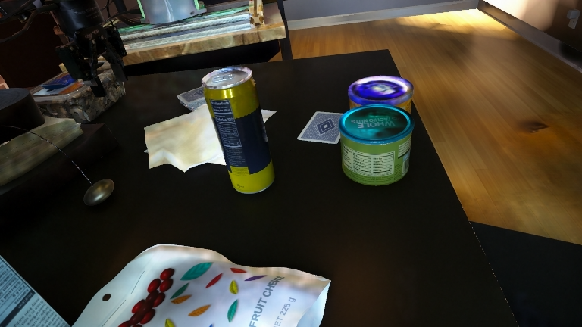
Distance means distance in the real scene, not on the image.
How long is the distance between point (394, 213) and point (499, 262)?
15.45 inches

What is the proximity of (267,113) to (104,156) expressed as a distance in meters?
0.277

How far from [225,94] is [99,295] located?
0.738ft

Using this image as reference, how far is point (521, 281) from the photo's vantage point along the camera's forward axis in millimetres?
568

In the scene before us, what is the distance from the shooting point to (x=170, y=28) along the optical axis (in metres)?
0.868

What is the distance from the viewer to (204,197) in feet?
1.372

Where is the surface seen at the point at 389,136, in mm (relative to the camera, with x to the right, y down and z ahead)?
(107, -29, 357)

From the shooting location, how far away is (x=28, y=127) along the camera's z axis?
0.469 meters

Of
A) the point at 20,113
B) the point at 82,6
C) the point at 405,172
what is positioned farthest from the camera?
the point at 82,6

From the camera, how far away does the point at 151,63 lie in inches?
35.14

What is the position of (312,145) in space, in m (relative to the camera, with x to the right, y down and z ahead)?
(0.031, -0.026, 0.479)

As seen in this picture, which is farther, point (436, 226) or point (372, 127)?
point (372, 127)

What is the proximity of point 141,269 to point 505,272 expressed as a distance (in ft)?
1.962

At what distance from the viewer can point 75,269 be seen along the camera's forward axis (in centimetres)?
35.1

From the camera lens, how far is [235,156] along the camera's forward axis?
0.373 m

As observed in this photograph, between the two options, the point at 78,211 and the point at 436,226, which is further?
the point at 78,211

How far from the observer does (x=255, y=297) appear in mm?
251
